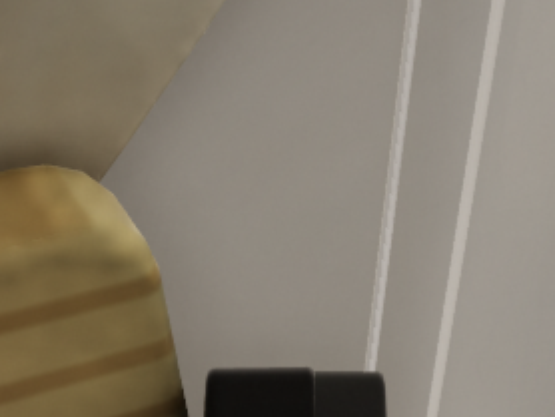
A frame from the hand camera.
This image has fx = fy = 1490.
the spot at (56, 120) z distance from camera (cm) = 9
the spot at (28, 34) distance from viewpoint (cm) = 8
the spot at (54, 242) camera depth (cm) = 8
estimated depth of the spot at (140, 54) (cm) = 9
